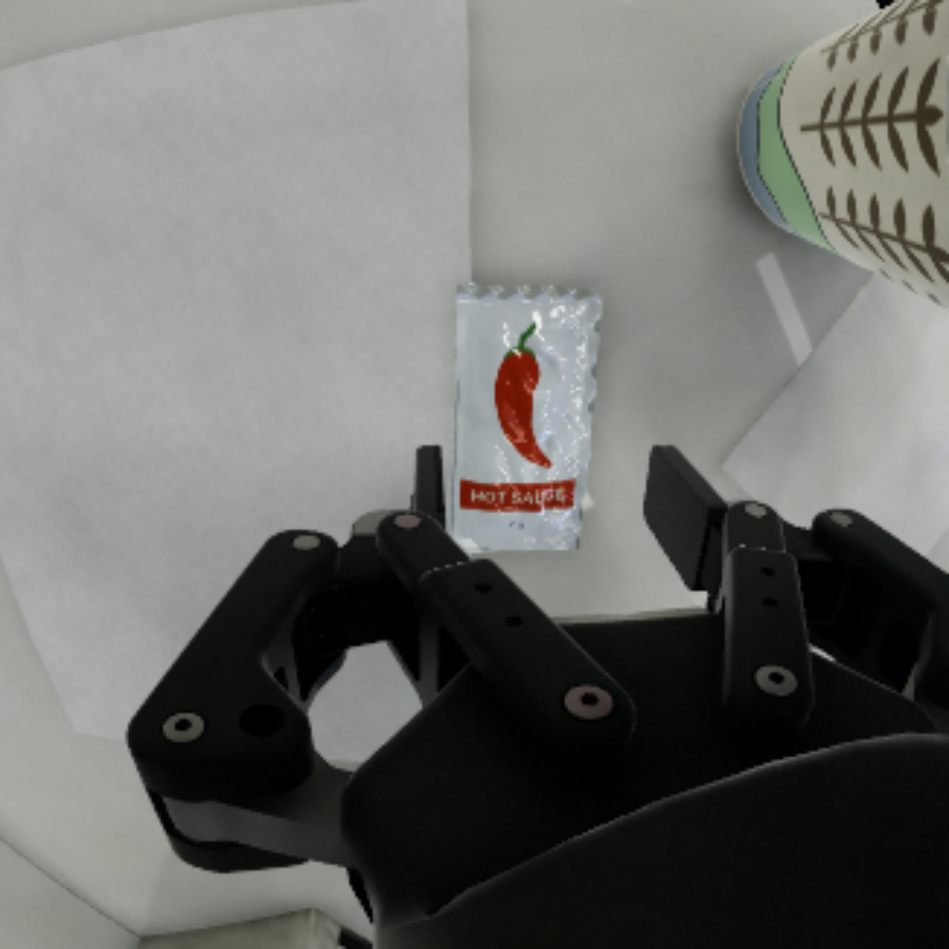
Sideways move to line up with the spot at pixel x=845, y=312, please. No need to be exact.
11 cm to the right
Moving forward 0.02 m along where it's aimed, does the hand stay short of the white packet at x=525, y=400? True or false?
true
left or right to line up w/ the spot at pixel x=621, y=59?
right
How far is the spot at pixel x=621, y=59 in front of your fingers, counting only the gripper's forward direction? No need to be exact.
~4 cm
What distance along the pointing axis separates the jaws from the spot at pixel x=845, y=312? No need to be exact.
~4 cm
